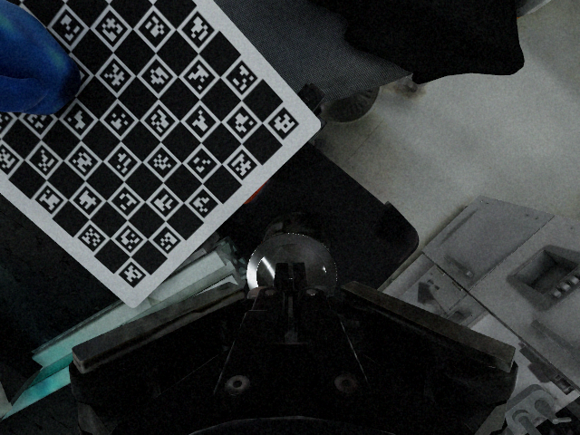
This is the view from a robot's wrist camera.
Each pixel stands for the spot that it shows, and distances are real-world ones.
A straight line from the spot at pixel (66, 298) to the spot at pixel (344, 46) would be four hundred seventy-four millimetres long.
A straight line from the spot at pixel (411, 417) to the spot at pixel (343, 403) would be eighteen millimetres long.
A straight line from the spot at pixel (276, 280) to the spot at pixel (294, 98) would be one hundred twenty-five millimetres long.
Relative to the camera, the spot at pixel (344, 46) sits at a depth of four hundred thirty-six millimetres.
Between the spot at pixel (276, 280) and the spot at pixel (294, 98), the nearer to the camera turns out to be the spot at pixel (276, 280).
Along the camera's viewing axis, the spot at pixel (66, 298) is two hundred ninety-two millimetres out.
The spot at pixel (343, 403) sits sixty-five millimetres from the camera.
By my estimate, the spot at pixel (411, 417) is sixty-nine millimetres from the camera.
